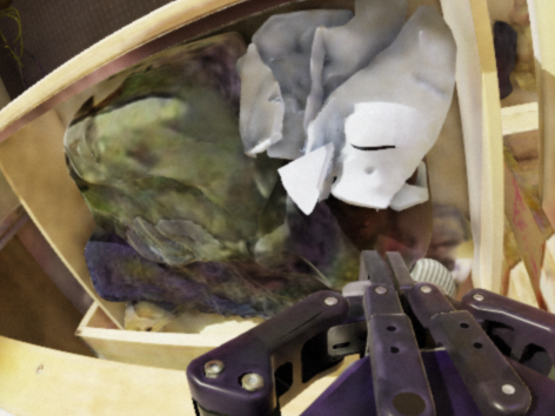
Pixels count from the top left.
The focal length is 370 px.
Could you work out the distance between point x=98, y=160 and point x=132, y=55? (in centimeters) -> roughly 9.4cm
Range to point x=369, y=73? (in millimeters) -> That's 268mm.
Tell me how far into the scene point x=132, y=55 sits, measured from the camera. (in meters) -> Looks like 0.283m.
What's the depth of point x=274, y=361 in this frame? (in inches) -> Roughly 3.6in.
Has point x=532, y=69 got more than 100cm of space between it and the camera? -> no
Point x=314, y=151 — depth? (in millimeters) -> About 305mm from the camera.
